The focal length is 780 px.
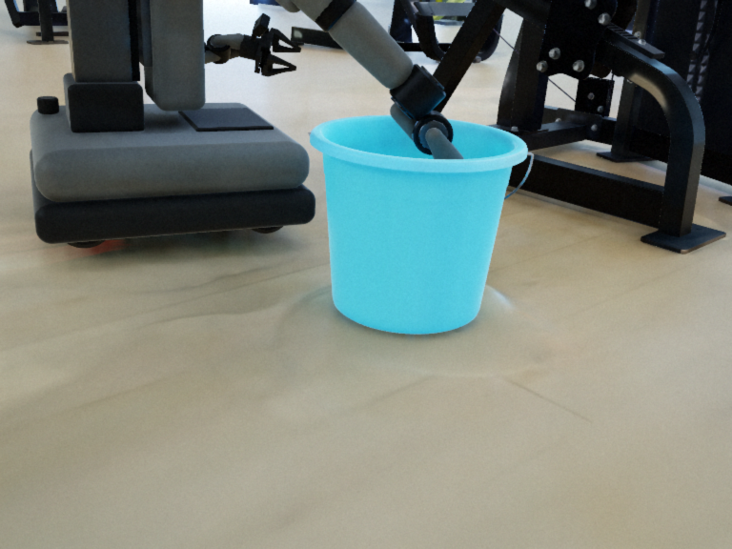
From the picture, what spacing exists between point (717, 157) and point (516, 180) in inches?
22.14

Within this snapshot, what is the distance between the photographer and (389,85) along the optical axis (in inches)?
43.31

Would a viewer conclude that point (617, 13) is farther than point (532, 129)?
No

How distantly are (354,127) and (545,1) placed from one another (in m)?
0.767

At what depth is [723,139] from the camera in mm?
1982

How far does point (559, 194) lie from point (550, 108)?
812 millimetres

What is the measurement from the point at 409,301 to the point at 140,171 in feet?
1.712

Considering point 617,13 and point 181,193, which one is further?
point 617,13

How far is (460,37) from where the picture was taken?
1943 mm

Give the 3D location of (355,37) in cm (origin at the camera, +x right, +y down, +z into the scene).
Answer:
(-1.4, -32.3, 106.8)

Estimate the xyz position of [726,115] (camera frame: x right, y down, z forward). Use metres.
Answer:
(0.907, -0.399, 1.967)

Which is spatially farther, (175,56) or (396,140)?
(175,56)

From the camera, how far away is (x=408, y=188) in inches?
41.58

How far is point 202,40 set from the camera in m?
1.430

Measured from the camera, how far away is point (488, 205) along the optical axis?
1.112 m

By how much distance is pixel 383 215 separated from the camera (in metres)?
1.085

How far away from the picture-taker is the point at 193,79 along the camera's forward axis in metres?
1.442

